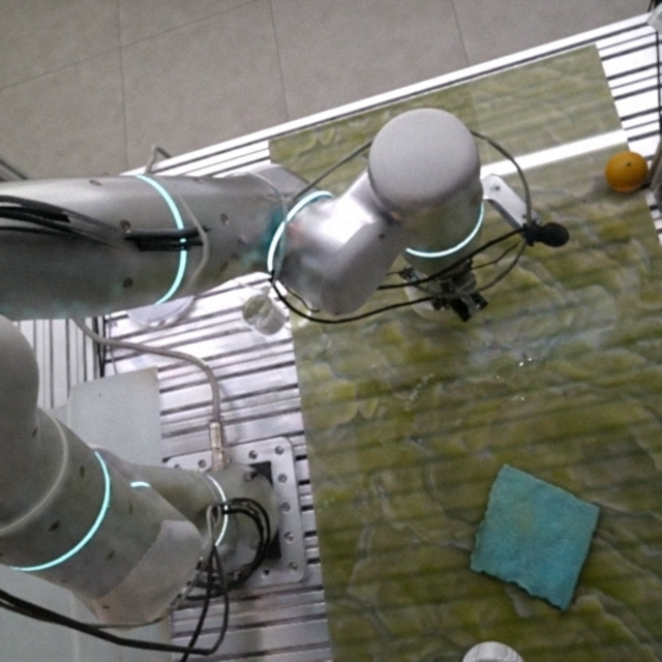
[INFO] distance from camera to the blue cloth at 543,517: 91.8 centimeters
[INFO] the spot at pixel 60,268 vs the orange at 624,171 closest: the spot at pixel 60,268
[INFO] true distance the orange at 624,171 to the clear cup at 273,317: 58.6 centimeters
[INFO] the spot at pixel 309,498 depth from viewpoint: 102.2 centimeters
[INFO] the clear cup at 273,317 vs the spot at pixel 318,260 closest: the spot at pixel 318,260
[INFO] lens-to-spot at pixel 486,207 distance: 107.2 centimeters
